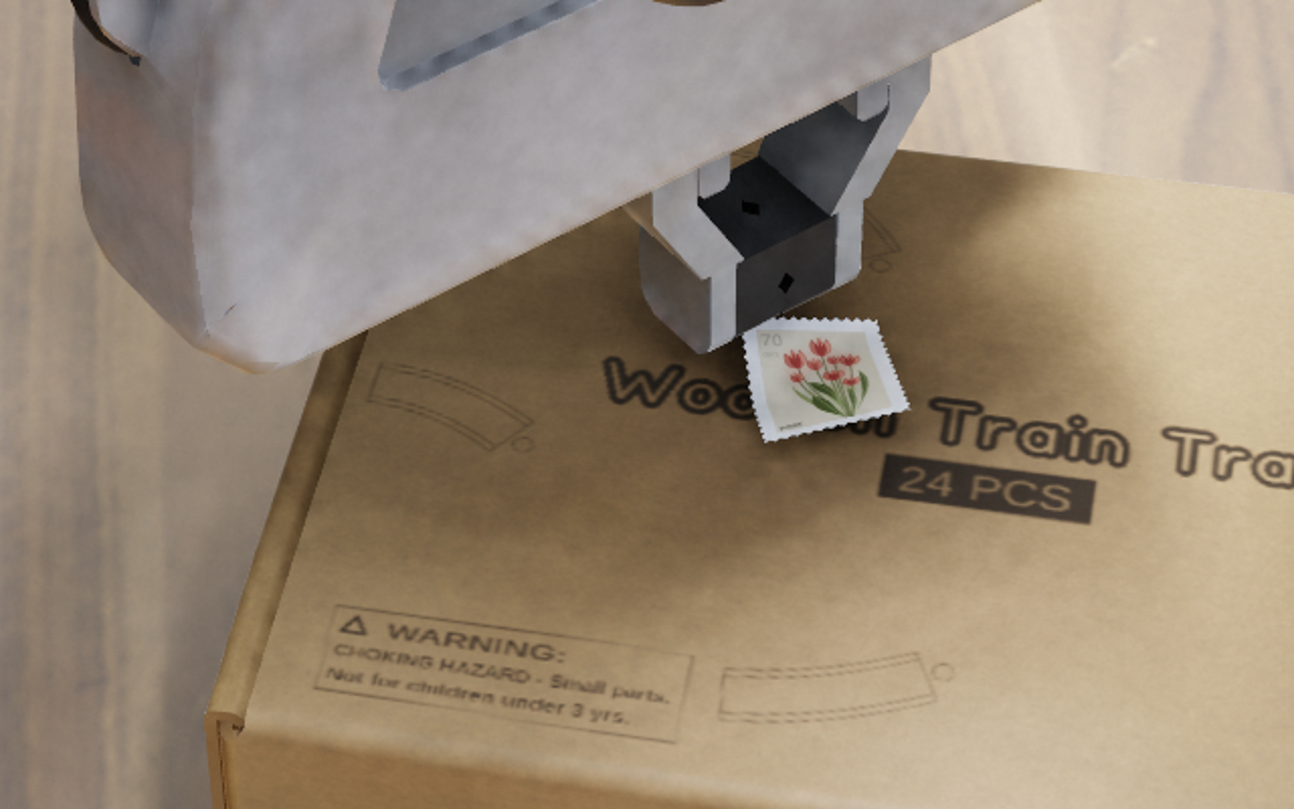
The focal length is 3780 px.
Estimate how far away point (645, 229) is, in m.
0.560
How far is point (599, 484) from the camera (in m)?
0.559
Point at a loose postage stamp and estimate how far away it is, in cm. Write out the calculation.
Location: (805, 391)
Edge pixels: (750, 385), (885, 353)
Apparent size = √((885 - 750)² + (385 - 353)²) = 139 px
Real size ≈ 2.2 cm
Distance from the camera = focal length × real size / apparent size = 3780 × 2.2 / 139 = 59.8 cm
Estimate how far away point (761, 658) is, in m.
0.535
